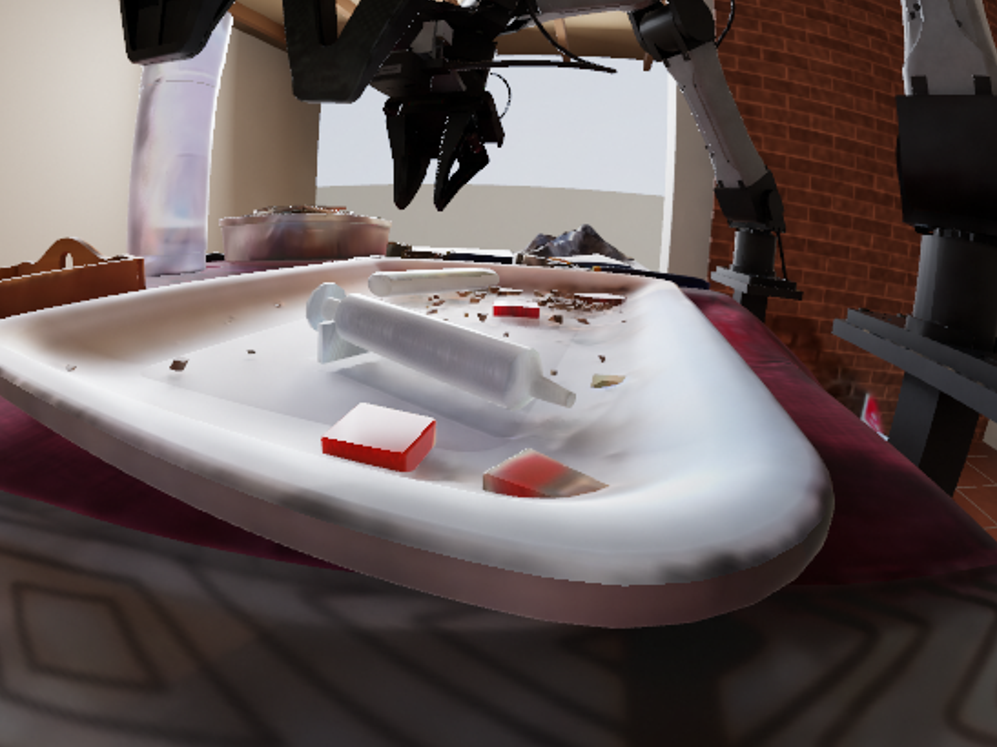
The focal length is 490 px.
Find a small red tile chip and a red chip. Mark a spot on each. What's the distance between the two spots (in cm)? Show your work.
Small red tile chip: pixel (387, 429), depth ≈ 7.7 cm
Red chip: pixel (509, 480), depth ≈ 6.3 cm
Difference across the image ≈ 1.9 cm
Depth difference = 7.7 − 6.3 = 1.4 cm
Total distance = √(difference across the image² + depth difference²) = √(1.9² + 1.4²) = 2.4 cm
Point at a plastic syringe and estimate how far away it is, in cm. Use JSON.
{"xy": [494, 363], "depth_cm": 9.7}
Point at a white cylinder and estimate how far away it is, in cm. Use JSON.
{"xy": [441, 277], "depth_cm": 25.7}
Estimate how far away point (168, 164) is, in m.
0.368
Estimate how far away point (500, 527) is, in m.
0.036
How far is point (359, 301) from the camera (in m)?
0.123
